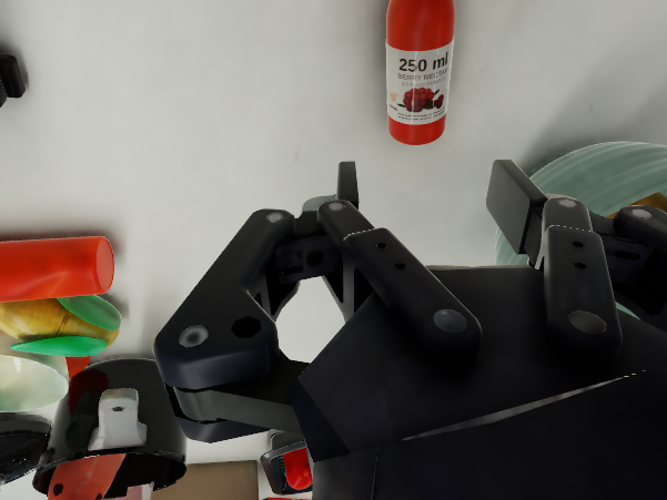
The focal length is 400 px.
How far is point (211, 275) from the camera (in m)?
0.094
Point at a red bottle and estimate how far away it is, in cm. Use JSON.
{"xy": [424, 111], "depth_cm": 20.3}
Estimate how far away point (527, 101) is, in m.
0.250
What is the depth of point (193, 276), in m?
0.304
